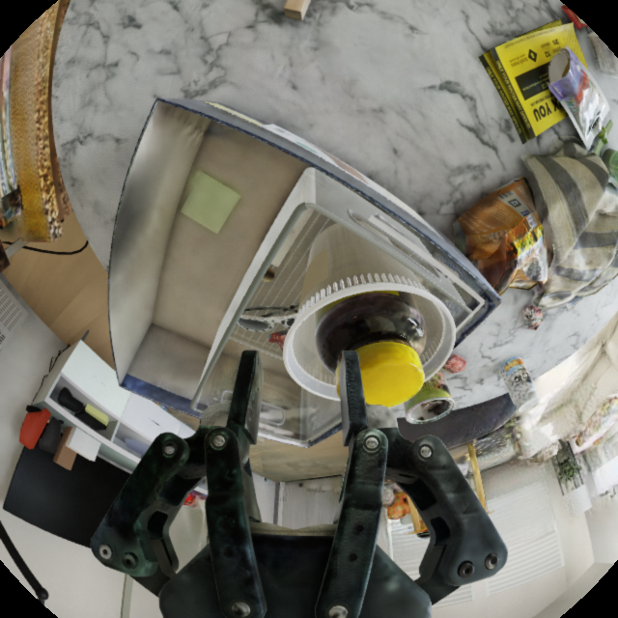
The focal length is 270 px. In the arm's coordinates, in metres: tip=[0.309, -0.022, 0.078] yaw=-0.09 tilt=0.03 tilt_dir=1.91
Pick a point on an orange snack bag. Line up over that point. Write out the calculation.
Orange snack bag: pixel (504, 242)
Going straight down, the gripper lands at: (306, 219)
Gap right in the picture ≈ 0.181 m
Gap up in the picture ≈ 0.016 m, after correcting for the viewing angle (in raw pixels, the point is below the landing spot)
Picture right, in the arm's axes = (cos(yaw), sin(yaw)) = (cos(-0.09), sin(-0.09)) = (0.996, -0.090)
Picture up, in the arm's axes = (-sin(yaw), cos(yaw)) = (0.090, 0.996)
Move = gap right × picture right + gap up × picture up = 0.181 × (0.996, -0.090) + 0.016 × (0.090, 0.996) = (0.182, 0.000) m
Target = tip + move = (0.309, -0.022) + (0.182, 0.000) = (0.491, -0.022) m
Length of the move = √(0.182² + 0.000²) = 0.182 m
Lined up before moving (within 0.02 m)? 0.182 ≥ 0.02, so no
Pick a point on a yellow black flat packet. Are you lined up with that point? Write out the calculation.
Yellow black flat packet: pixel (508, 102)
Going straight down, the gripper lands at: (306, 219)
Gap right in the picture ≈ 0.198 m
Gap up in the picture ≈ 0.149 m
Picture right, in the arm's axes = (cos(yaw), sin(yaw)) = (cos(-0.09), sin(-0.09)) = (0.996, -0.090)
Picture up, in the arm's axes = (-sin(yaw), cos(yaw)) = (0.090, 0.996)
Move = gap right × picture right + gap up × picture up = 0.198 × (0.996, -0.090) + 0.149 × (0.090, 0.996) = (0.211, 0.131) m
Target = tip + move = (0.309, -0.022) + (0.211, 0.131) = (0.520, 0.109) m
Length of the move = √(0.211² + 0.131²) = 0.248 m
Lined up (within 0.02 m)? 0.248 ≥ 0.02, so no
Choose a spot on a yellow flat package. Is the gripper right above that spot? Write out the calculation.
Yellow flat package: pixel (535, 110)
Going straight down, the gripper lands at: (306, 219)
Gap right in the picture ≈ 0.232 m
Gap up in the picture ≈ 0.152 m
Picture right, in the arm's axes = (cos(yaw), sin(yaw)) = (cos(-0.09), sin(-0.09)) = (0.996, -0.090)
Picture up, in the arm's axes = (-sin(yaw), cos(yaw)) = (0.090, 0.996)
Move = gap right × picture right + gap up × picture up = 0.232 × (0.996, -0.090) + 0.152 × (0.090, 0.996) = (0.245, 0.131) m
Target = tip + move = (0.309, -0.022) + (0.245, 0.131) = (0.554, 0.109) m
Length of the move = √(0.245² + 0.131²) = 0.278 m
Lined up (within 0.02 m)? 0.278 ≥ 0.02, so no
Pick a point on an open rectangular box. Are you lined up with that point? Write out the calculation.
Open rectangular box: pixel (151, 329)
Going straight down, the gripper lands at: (306, 219)
Gap right in the picture ≈ -0.223 m
Gap up in the picture ≈ -0.148 m
Picture right, in the arm's axes = (cos(yaw), sin(yaw)) = (cos(-0.09), sin(-0.09)) = (0.996, -0.090)
Picture up, in the arm's axes = (-sin(yaw), cos(yaw)) = (0.090, 0.996)
Move = gap right × picture right + gap up × picture up = -0.223 × (0.996, -0.090) + (-0.148) × (0.090, 0.996) = (-0.235, -0.127) m
Target = tip + move = (0.309, -0.022) + (-0.235, -0.127) = (0.074, -0.149) m
Length of the move = √((-0.235)² + (-0.127)²) = 0.267 m
Lined up (within 0.02 m)? 0.267 ≥ 0.02, so no
